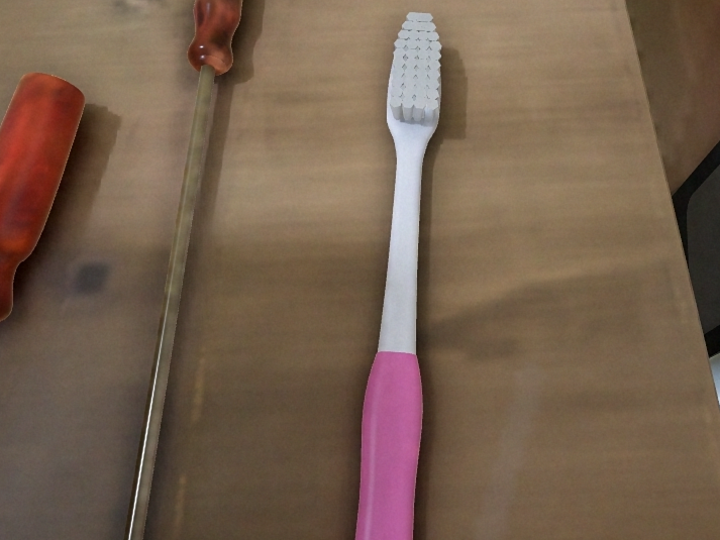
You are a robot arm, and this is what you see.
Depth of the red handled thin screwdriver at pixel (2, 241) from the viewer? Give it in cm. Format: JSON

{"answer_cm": 15.3}

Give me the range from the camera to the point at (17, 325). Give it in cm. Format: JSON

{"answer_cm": 16.0}

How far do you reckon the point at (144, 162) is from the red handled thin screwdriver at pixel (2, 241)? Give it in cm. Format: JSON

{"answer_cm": 3.6}

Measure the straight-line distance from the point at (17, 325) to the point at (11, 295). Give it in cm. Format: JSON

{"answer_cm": 0.8}

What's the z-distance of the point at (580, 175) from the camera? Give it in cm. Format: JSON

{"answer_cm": 16.9}

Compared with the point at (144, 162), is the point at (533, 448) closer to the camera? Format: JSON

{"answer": true}

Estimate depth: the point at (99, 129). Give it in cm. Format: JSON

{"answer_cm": 17.6}

